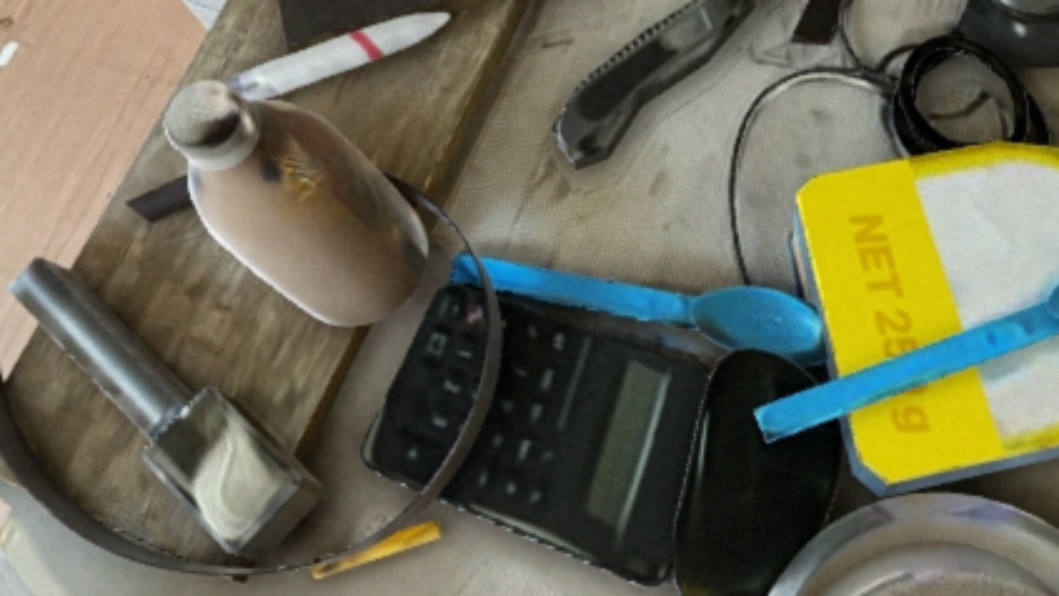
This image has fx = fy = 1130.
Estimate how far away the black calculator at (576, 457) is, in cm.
50.1
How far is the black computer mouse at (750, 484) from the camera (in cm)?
47.9
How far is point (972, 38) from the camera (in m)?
0.57
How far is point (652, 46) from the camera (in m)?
0.58
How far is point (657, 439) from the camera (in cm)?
50.3
